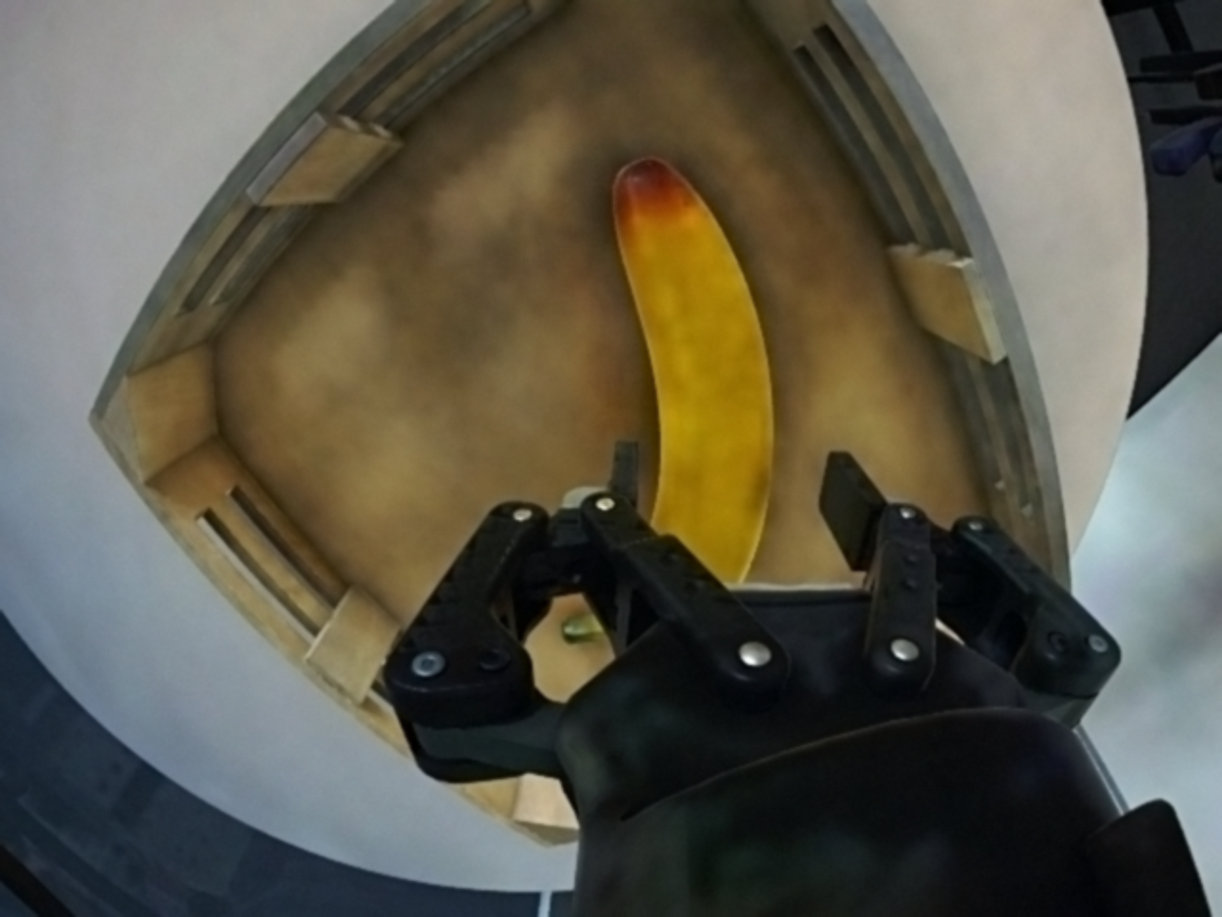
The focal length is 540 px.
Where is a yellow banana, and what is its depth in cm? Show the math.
Position in the image: (711, 520)
Opposite edges: (655, 374), (767, 361)
Span in pixels = √((767 - 655)² + (374 - 361)²) = 113 px
Real span ≈ 3.2 cm
Distance from the camera = focal length × real span / span in pixels = 540 × 3.2 / 113 = 15.3 cm
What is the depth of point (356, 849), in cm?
39.2
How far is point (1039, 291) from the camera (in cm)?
15.9
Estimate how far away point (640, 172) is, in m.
0.129
